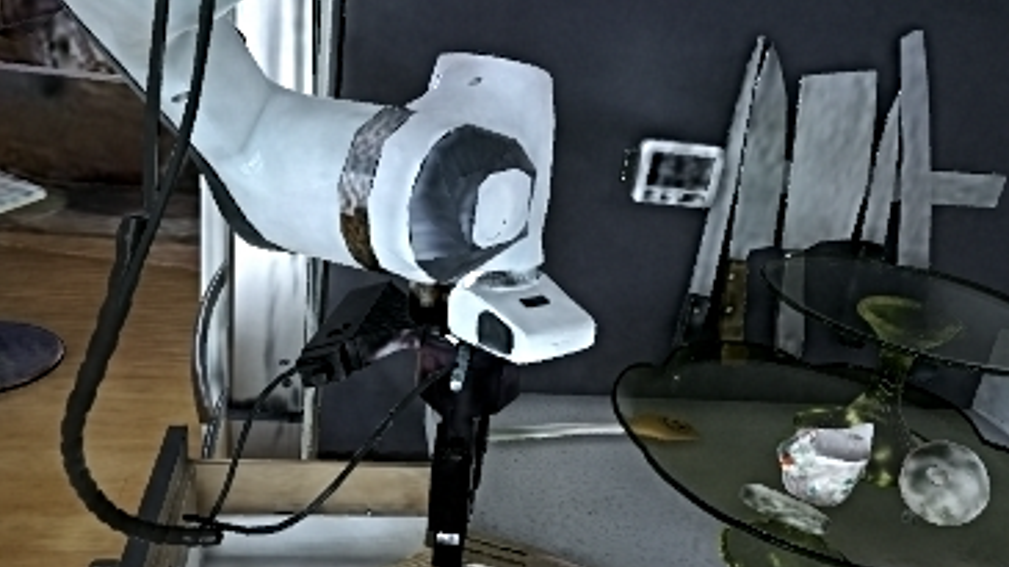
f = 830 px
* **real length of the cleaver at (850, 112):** 0.16 m
